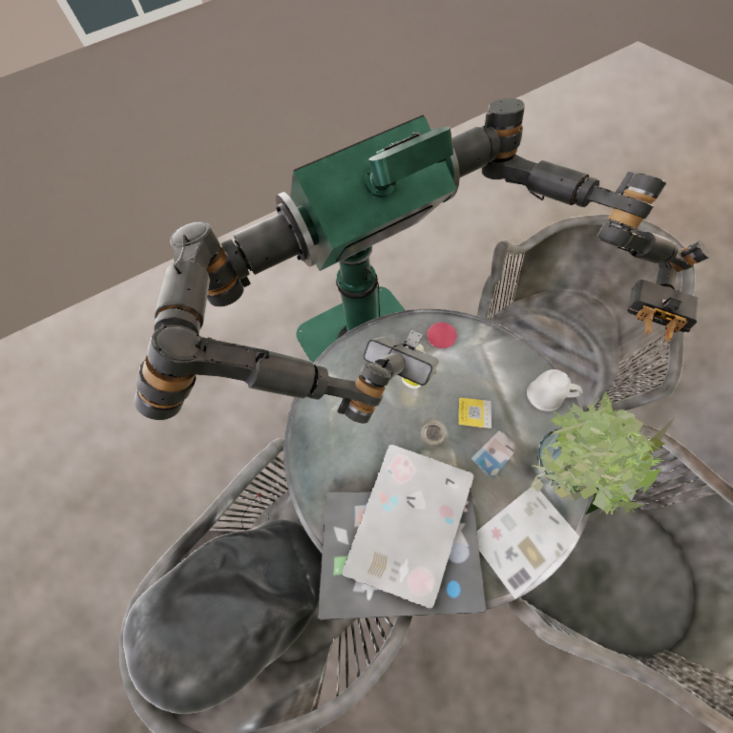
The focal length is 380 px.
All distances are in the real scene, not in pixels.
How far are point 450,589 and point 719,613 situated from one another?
748mm

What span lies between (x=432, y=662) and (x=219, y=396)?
56.38 inches

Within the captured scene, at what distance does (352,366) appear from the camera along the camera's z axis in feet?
3.671

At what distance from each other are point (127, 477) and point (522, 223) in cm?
251.8

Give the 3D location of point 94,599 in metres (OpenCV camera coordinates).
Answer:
(-1.087, 0.931, 1.523)

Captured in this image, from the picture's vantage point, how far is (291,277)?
2228mm

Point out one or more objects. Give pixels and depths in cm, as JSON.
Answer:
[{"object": "chair", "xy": [562, 294], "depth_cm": 152.9}, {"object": "white mug", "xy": [551, 384], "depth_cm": 95.2}, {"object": "green plant", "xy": [569, 463], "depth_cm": 83.7}, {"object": "white printed sheet", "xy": [515, 554], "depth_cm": 87.0}, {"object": "dark grey laptop", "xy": [340, 532], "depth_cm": 89.2}, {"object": "silver laptop", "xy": [431, 497], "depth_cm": 89.4}]

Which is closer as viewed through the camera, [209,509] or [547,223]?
[209,509]

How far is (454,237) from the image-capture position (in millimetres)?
2293

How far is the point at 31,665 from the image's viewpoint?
1.435 meters

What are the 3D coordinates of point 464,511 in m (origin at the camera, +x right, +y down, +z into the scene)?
(0.229, 0.339, 0.895)

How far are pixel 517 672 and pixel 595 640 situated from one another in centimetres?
47.6

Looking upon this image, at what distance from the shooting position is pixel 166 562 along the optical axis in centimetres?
85.3

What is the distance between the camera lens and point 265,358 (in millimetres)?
549

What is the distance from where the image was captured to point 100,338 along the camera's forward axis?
211.1cm

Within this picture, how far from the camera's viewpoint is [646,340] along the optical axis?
128.1cm

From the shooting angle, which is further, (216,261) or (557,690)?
(557,690)

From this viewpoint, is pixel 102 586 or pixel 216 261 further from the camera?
pixel 102 586
